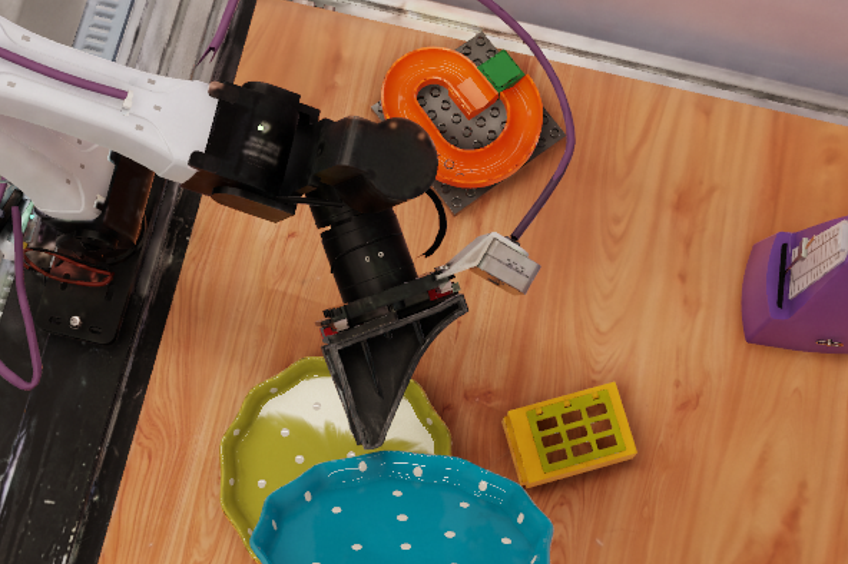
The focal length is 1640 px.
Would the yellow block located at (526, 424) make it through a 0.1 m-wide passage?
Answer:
yep
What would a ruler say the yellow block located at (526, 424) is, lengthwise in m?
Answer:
approximately 0.10 m
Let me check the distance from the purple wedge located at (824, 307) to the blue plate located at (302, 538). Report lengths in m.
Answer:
approximately 0.50 m
